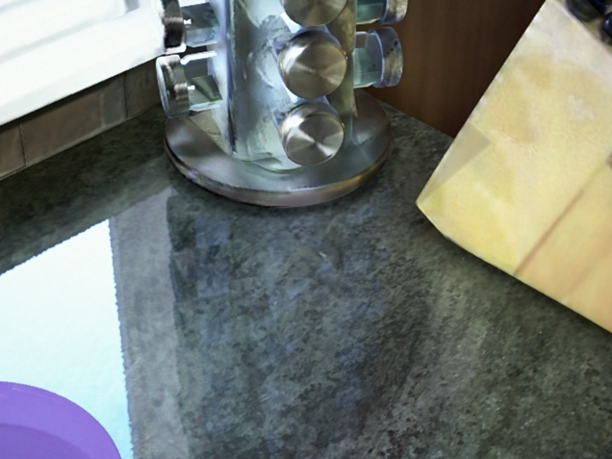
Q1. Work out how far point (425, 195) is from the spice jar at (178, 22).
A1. Close to 21.6 cm.

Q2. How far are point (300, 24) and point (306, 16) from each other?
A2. Around 0.7 cm, point to point.

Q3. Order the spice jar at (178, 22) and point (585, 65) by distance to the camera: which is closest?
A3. Point (585, 65) is nearer the lens.

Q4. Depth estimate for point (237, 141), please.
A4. It's 88.8 cm away.

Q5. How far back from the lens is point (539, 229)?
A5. Depth: 78.5 cm.

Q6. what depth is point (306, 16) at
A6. I'd estimate 77.8 cm.

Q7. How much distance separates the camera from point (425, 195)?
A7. Its depth is about 85.0 cm.

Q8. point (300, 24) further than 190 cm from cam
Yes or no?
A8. No.

